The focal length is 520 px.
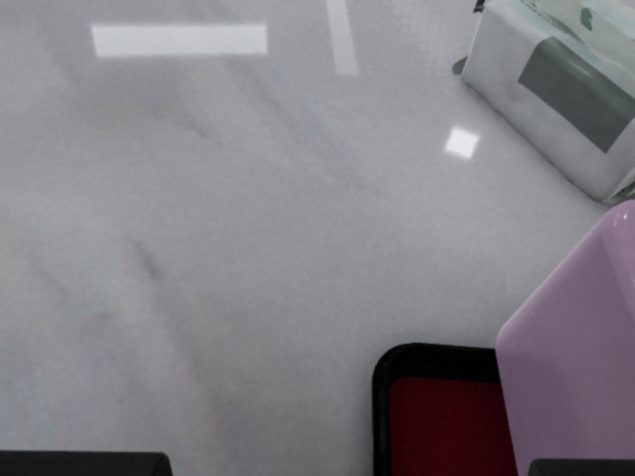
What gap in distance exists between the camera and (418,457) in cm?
16.4

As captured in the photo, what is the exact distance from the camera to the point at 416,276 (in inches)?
8.16

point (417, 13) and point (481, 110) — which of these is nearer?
point (481, 110)

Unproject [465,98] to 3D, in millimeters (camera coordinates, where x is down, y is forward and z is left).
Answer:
(-76, 278, -81)

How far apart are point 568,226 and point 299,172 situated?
0.414 feet

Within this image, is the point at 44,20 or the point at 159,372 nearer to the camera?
the point at 159,372

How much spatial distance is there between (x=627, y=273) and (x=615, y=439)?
0.108 feet

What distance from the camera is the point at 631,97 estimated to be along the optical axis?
22.0cm

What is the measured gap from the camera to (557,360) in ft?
0.40

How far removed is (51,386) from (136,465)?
141mm

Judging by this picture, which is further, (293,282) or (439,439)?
(293,282)

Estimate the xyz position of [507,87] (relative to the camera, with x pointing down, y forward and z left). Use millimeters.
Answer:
(-77, 261, -98)

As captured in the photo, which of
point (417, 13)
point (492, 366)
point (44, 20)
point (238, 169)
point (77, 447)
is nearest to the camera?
point (77, 447)

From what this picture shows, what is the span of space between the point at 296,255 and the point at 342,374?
5.1 cm

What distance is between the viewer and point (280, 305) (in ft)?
0.63

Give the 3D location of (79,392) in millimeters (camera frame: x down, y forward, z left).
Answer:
(49, 167, 74)

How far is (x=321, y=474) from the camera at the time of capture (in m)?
0.16

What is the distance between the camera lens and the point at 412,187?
0.23m

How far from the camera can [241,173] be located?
228 millimetres

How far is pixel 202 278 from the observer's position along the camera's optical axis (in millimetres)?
196

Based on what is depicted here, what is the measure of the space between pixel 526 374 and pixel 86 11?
27.5 centimetres

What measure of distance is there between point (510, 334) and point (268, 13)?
234mm

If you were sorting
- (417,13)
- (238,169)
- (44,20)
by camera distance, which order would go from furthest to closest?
(417,13)
(44,20)
(238,169)
